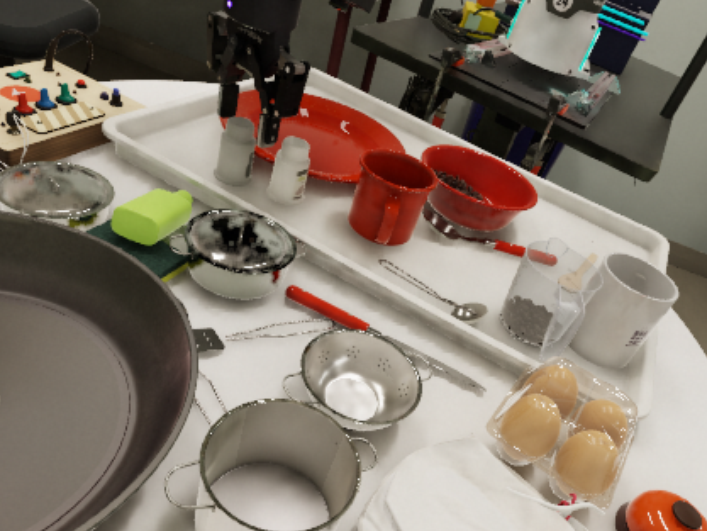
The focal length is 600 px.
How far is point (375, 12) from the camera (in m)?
2.35
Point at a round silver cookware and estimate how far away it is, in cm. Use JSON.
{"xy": [61, 189], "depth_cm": 54.9}
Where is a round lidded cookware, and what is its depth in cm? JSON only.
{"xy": [236, 229], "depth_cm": 56.1}
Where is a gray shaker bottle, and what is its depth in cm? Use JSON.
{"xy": [234, 134], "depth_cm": 65.5}
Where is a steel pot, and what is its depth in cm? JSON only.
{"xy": [261, 494], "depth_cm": 40.6}
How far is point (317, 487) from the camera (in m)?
0.42
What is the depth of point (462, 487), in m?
0.43
